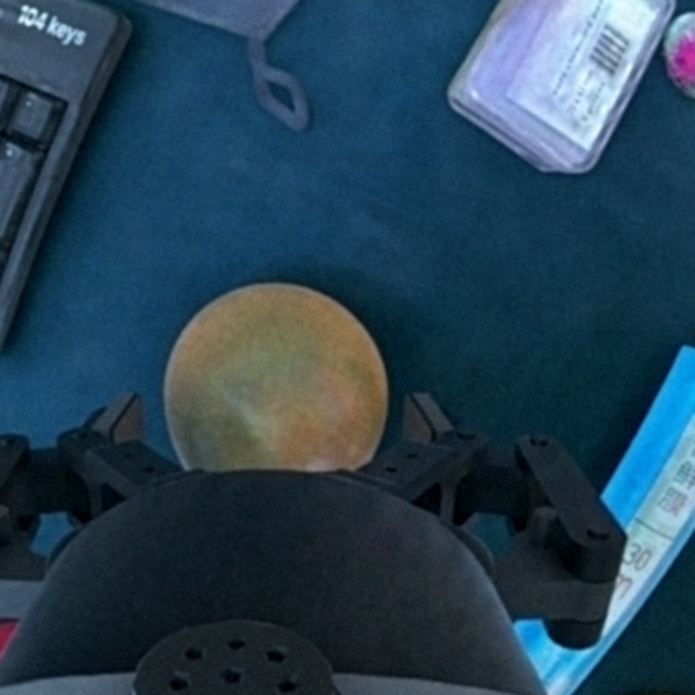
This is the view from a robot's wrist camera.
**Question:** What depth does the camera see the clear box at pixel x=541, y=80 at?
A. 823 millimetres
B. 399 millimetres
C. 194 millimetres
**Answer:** C

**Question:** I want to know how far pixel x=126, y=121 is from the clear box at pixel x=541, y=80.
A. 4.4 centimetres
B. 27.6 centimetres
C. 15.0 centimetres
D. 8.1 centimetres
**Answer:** C

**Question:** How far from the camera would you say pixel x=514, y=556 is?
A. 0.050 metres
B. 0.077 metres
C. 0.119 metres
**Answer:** C

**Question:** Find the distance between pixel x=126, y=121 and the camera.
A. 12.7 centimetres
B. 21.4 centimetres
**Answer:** B

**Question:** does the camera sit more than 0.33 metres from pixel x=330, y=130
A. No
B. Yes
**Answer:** A

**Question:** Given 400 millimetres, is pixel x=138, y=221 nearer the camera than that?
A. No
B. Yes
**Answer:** B

